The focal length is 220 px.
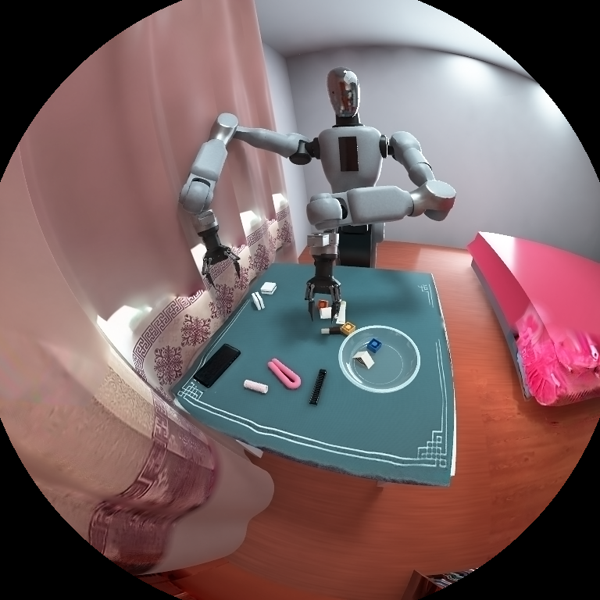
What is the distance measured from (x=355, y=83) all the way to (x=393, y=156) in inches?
13.46

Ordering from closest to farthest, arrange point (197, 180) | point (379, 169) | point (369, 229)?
point (197, 180)
point (379, 169)
point (369, 229)

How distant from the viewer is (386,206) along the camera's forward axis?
1.682ft

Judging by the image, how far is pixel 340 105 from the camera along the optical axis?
23.57 inches

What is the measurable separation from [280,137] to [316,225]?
0.498 metres

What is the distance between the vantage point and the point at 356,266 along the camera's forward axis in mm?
1072

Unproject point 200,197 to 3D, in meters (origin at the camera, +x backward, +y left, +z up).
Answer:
(-0.516, 0.270, 0.278)

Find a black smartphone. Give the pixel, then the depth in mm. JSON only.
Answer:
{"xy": [223, 359], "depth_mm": 661}

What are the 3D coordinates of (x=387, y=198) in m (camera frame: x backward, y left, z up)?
(-0.508, -0.228, 0.267)

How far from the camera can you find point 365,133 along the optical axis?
2.118 feet

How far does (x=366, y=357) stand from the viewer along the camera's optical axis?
58.0 cm

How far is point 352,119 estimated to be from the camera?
0.649 metres

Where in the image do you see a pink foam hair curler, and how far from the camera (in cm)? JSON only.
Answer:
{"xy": [275, 365], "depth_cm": 62.3}

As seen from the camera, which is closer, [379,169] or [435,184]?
[435,184]

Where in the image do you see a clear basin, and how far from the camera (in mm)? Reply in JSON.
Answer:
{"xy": [391, 370], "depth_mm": 557}

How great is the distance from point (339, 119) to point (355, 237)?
525mm

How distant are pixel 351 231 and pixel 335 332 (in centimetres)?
48.9

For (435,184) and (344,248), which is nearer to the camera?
(435,184)

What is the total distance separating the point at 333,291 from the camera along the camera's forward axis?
1.937 ft

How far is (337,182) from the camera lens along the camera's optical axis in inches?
31.32
